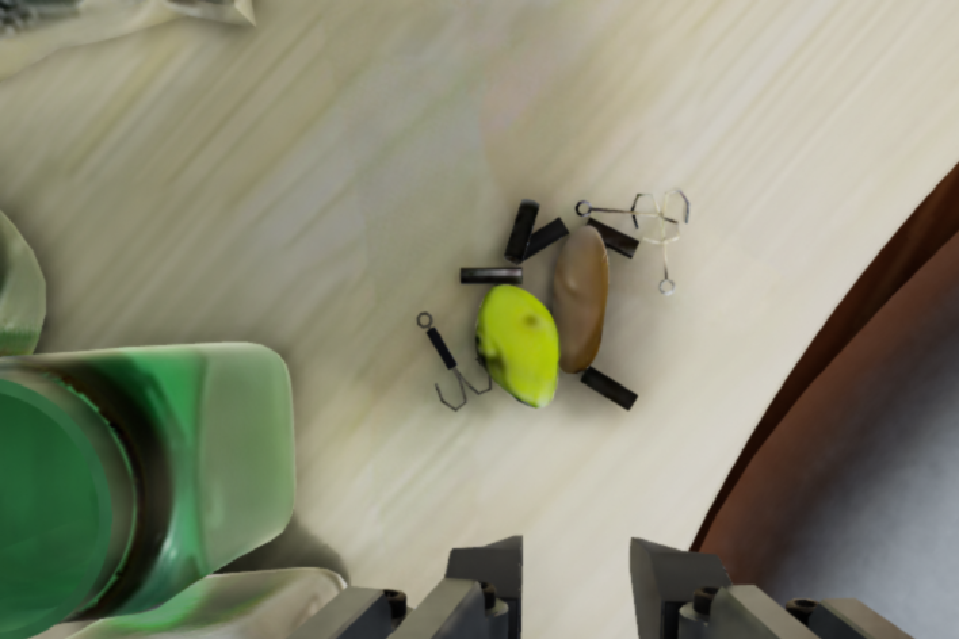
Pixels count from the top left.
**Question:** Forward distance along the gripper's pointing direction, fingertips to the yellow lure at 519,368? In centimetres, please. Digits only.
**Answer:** 6.5

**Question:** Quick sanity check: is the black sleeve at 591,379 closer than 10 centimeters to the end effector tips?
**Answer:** yes

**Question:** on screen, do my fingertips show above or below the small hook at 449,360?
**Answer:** below

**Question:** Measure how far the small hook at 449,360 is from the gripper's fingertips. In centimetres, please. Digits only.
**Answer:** 8.5

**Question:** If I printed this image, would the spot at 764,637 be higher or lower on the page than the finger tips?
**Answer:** lower

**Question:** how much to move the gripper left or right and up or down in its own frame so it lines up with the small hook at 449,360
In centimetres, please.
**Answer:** left: 3.2; up: 3.1

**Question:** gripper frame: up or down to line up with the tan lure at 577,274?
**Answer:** up

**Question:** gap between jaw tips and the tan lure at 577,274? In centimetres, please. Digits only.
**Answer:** 8.7

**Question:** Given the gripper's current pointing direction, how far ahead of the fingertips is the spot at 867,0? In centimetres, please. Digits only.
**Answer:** 8.3

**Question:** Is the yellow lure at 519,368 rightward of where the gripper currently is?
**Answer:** no

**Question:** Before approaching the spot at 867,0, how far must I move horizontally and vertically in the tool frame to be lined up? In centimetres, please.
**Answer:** right: 7.9; up: 12.5

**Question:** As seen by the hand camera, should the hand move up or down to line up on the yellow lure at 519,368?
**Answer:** up

